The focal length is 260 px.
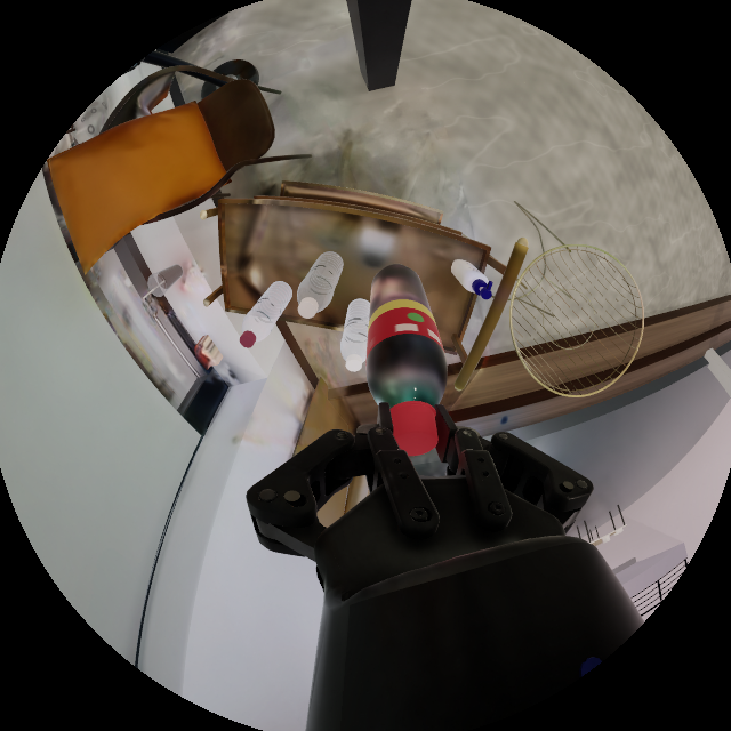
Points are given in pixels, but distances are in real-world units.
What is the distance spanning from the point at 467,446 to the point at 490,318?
0.45 meters

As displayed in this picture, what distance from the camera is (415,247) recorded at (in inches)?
21.33

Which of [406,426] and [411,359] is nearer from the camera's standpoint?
[406,426]

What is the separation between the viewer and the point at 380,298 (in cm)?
23.5

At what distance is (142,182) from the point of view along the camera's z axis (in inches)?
15.09

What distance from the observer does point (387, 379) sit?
165mm

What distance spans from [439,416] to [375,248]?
0.50m

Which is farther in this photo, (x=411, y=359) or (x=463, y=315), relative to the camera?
(x=463, y=315)

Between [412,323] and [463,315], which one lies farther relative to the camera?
[463,315]

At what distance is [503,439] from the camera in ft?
0.37

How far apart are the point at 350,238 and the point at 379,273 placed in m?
0.31

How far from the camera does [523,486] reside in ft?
0.32

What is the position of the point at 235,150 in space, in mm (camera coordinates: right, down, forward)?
(-412, -685, 559)

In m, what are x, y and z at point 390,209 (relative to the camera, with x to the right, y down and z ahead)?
(0.096, -0.610, 0.896)

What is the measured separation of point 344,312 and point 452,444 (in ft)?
1.88

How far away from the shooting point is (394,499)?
0.07m

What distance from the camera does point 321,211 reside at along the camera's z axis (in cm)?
49.6
